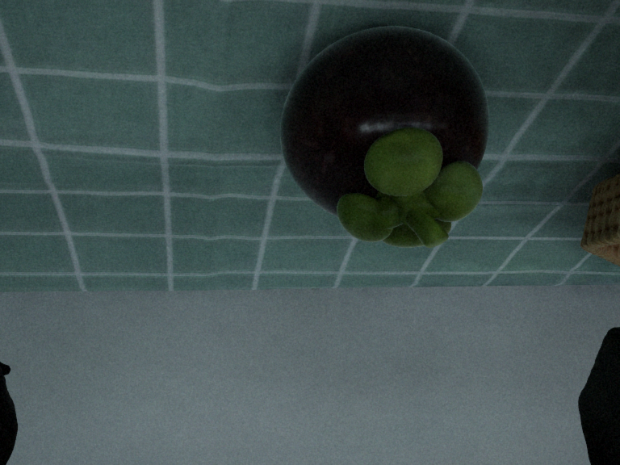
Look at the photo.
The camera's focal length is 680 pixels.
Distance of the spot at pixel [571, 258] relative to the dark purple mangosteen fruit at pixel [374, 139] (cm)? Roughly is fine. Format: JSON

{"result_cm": 25}

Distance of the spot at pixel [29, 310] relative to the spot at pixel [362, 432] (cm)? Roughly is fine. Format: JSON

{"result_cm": 19}

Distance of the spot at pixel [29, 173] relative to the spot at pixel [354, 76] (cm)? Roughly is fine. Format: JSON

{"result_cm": 15}

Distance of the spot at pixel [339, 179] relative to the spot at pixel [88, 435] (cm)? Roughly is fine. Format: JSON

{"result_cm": 23}

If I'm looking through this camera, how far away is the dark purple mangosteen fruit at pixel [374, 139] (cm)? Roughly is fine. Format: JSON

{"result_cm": 18}

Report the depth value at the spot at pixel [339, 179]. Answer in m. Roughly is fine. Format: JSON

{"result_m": 0.19}

